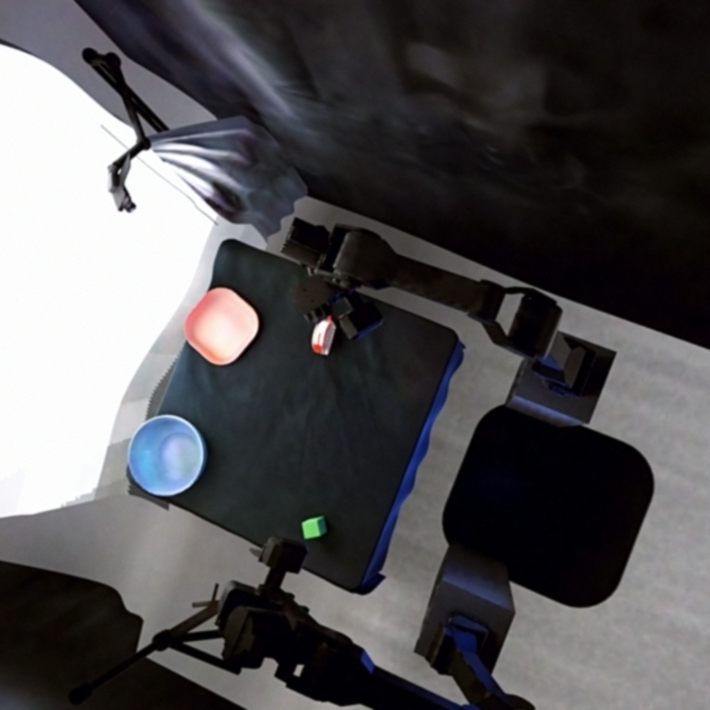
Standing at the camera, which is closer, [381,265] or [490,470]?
[381,265]

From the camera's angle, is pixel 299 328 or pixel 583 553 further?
pixel 583 553

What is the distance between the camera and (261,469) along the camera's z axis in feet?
4.566

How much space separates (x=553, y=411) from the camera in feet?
4.434

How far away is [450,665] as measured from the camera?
1.121m

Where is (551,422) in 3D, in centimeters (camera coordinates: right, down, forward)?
(46.7, 16.0, 172.5)

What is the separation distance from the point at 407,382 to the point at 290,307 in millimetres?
273

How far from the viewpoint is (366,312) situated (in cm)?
114.1

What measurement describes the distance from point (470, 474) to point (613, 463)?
0.349 metres

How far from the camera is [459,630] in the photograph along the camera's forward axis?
116.7 cm

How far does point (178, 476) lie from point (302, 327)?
376mm

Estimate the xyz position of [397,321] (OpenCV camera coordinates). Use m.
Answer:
(0.081, -0.064, 1.378)

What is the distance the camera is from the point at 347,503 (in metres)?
1.357

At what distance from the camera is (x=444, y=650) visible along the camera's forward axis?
114.2 centimetres

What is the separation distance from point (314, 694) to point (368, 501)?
1.644 feet

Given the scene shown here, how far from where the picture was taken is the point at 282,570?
1025 millimetres

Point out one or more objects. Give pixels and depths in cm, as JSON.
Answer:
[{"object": "tape measure", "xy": [325, 336], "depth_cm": 133.9}, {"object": "pink dish", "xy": [234, 328], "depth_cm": 142.9}, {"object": "blue bowl", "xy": [165, 456], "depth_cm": 142.1}]

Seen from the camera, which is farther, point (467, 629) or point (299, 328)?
point (299, 328)
